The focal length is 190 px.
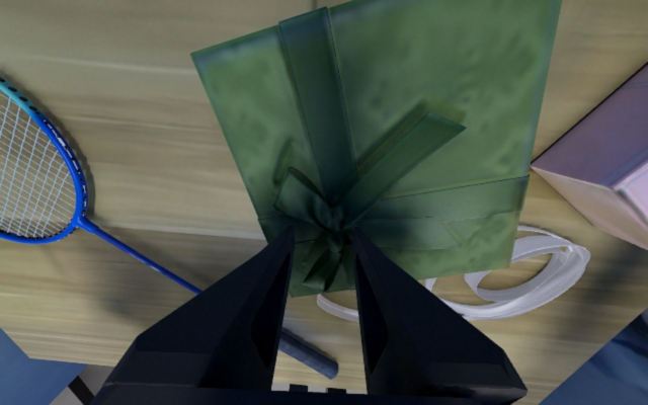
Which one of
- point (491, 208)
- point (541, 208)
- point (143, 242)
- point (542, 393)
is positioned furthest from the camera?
point (542, 393)

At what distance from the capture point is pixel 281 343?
29.5 centimetres

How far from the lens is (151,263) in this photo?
0.248 m

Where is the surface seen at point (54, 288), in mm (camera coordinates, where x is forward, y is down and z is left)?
(295, 130, 410)

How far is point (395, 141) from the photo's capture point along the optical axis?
0.098m

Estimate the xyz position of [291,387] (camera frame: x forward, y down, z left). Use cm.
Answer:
(47.0, 44.8, 8.0)

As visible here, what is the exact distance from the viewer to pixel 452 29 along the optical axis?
7.9 centimetres

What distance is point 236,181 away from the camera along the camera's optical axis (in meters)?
0.214

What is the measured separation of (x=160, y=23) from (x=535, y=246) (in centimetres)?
41.9

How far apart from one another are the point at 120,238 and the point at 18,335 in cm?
35.9

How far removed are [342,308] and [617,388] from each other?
1.527 ft

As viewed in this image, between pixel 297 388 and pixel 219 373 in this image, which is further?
pixel 297 388

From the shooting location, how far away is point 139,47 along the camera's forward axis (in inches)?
6.55

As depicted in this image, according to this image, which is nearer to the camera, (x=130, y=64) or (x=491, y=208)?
(x=491, y=208)

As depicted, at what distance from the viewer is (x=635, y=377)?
295 mm

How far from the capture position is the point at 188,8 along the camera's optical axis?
15.5 centimetres

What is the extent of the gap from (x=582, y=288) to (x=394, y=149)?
14.82 inches

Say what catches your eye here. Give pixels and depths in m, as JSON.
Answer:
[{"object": "long white strip", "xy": [574, 266], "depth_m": 0.230}, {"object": "blue badminton racket", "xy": [69, 159], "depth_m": 0.196}]
